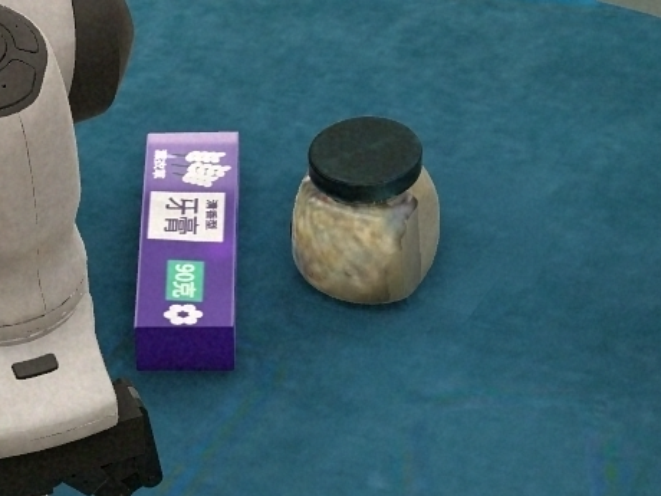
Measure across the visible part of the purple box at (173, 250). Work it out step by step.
Real size ≈ 5.9 cm
Endpoints: (139, 250), (236, 252)
Size in the image = √((236 - 139)² + (252 - 250)²) = 97 px
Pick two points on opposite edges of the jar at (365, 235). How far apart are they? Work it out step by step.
Real size ≈ 9.4 cm
Endpoints: (291, 238), (439, 234)
Size in the image = √((439 - 291)² + (238 - 234)²) = 148 px
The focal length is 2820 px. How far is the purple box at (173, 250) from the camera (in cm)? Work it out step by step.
Distance from the camera = focal length · real size / size in the image = 2820 · 5.9 / 97 = 171.5 cm
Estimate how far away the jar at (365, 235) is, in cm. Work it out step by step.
Distance from the camera = focal length · real size / size in the image = 2820 · 9.4 / 148 = 179.1 cm
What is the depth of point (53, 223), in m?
1.29
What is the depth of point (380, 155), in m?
1.67
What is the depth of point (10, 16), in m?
1.28
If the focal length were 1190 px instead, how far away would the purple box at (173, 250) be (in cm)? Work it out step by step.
Distance from the camera = focal length · real size / size in the image = 1190 · 5.9 / 97 = 72.4 cm
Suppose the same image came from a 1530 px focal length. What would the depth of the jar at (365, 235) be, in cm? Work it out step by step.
Distance from the camera = focal length · real size / size in the image = 1530 · 9.4 / 148 = 97.2 cm
